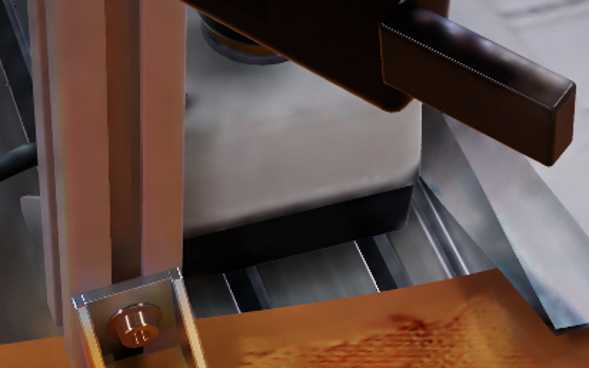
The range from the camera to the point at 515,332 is 19.8in.
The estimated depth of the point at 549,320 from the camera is 19.7in.
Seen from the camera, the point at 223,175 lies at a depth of 19.1in.
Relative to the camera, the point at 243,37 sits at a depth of 18.8in.
